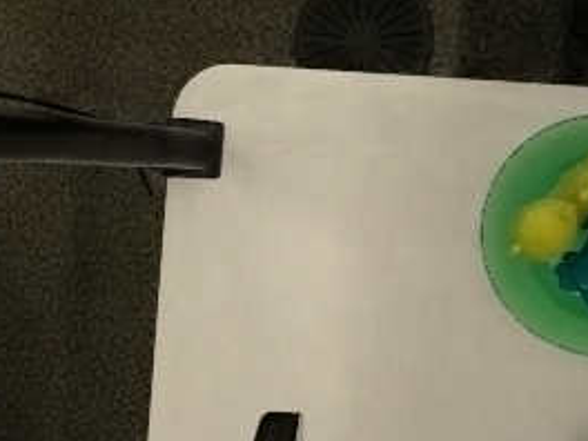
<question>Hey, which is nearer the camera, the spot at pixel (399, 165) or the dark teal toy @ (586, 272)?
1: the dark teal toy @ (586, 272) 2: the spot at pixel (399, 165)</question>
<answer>1</answer>
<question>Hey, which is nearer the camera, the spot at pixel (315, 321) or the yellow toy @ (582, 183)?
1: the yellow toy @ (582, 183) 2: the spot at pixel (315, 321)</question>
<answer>1</answer>
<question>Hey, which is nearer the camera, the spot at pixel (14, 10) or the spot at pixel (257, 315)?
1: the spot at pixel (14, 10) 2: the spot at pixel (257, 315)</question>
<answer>2</answer>
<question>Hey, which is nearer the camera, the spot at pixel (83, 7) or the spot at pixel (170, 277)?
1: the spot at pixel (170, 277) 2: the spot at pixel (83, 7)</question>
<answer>1</answer>
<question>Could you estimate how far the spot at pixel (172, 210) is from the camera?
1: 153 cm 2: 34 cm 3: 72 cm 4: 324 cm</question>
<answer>3</answer>
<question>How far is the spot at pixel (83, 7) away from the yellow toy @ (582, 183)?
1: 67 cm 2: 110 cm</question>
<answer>2</answer>
